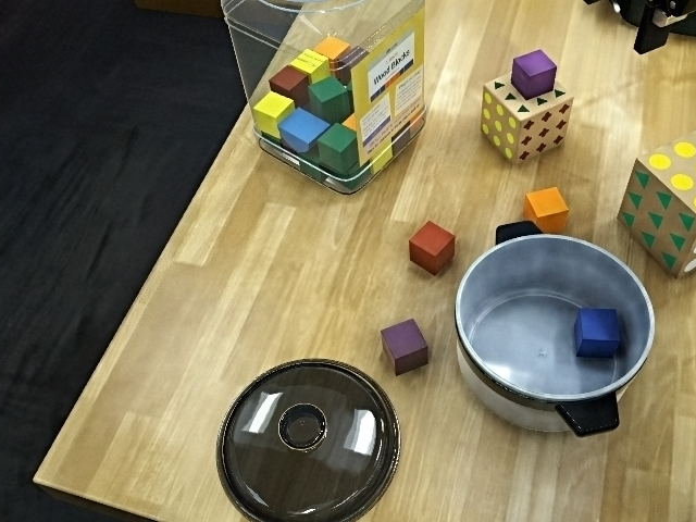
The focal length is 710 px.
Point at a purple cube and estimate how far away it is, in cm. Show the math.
Position in the image: (539, 70)
Endpoints: (511, 82), (556, 66)
Span in the image = sqrt((556 - 511)**2 + (82 - 66)**2) = 48 px
Real span ~ 4.1 cm
Depth = focal length * real span / span in the image = 710 * 4.1 / 48 = 60.6 cm
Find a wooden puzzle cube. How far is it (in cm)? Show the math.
Position in the image: (532, 128)
Endpoints: (481, 113), (567, 128)
Span in the image = sqrt((567 - 481)**2 + (128 - 113)**2) = 87 px
Real span ~ 7.4 cm
Depth = focal length * real span / span in the image = 710 * 7.4 / 87 = 60.4 cm
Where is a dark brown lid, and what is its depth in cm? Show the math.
Position in the image: (331, 427)
Endpoints: (217, 440), (401, 440)
Span in the image = 401 - 217 = 184 px
Real span ~ 12.3 cm
Depth = focal length * real span / span in the image = 710 * 12.3 / 184 = 47.5 cm
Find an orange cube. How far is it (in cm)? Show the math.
Position in the image: (550, 212)
Endpoints: (524, 216), (566, 207)
Span in the image = sqrt((566 - 524)**2 + (216 - 207)**2) = 43 px
Real span ~ 3.5 cm
Depth = focal length * real span / span in the image = 710 * 3.5 / 43 = 57.8 cm
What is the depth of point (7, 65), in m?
1.990
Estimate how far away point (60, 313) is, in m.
1.475
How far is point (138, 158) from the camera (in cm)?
172.7
